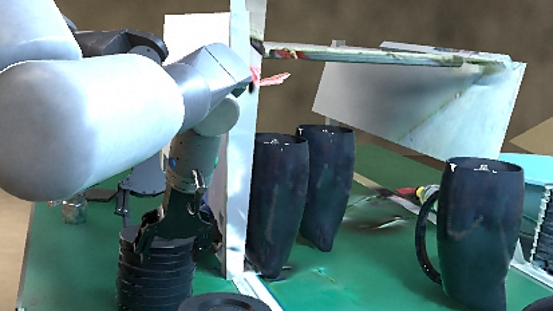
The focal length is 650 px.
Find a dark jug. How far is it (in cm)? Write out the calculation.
Location: (484, 231)
Endpoints: (456, 302), (478, 158)
Span in pixels = sqrt((478 - 456)**2 + (302 - 158)**2) = 146 px
Actual span ~ 23.1 cm
Depth = focal length * actual span / span in pixels = 650 * 23.1 / 146 = 102.8 cm
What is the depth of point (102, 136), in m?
0.390
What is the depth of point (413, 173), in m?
2.052
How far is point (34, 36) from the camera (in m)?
0.396
